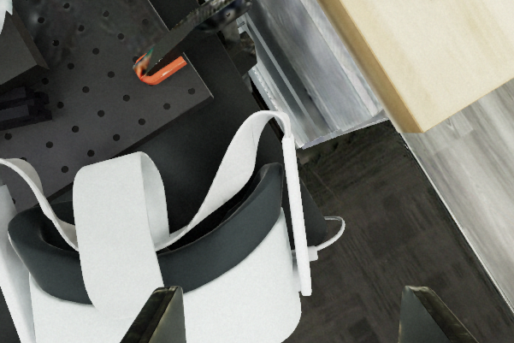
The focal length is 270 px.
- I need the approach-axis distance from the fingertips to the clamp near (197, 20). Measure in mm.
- 154 millimeters
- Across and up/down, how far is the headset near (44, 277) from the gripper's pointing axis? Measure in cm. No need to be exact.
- left by 13 centimeters, down by 4 centimeters
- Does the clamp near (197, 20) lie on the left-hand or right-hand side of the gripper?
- left
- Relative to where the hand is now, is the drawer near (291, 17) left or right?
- right
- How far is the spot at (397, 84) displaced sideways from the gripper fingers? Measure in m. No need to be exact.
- right by 0.10 meters
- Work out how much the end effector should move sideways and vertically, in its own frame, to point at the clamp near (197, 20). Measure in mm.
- left by 64 millimeters, up by 124 millimeters
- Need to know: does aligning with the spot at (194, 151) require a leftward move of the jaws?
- yes
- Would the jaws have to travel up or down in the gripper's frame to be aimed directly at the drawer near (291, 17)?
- up
